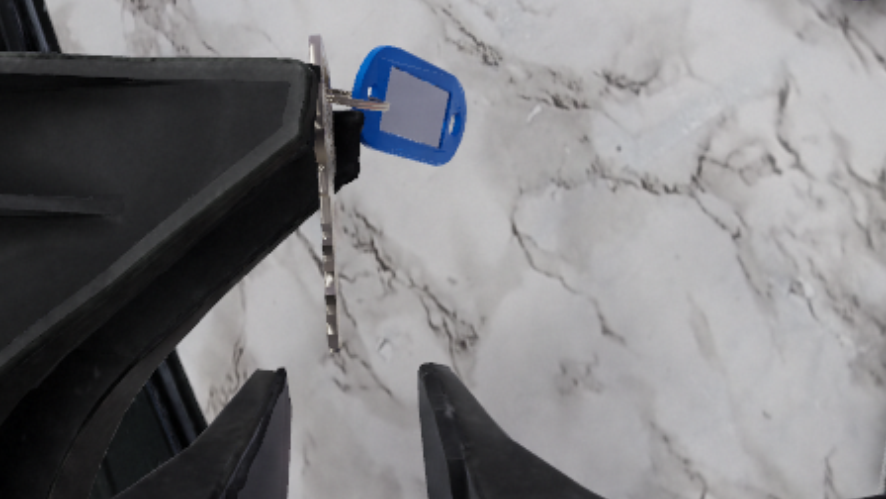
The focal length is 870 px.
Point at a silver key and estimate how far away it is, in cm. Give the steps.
Location: (329, 242)
Opposite edges: (317, 34), (337, 352)
Apparent size = sqrt((337 - 317)^2 + (352 - 34)^2) = 319 px
Physical size ≈ 5.1 cm
Distance = focal length * physical size / apparent size = 870 * 5.1 / 319 = 13.9 cm
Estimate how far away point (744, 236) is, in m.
0.241
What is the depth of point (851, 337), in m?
0.224
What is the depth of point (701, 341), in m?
0.247
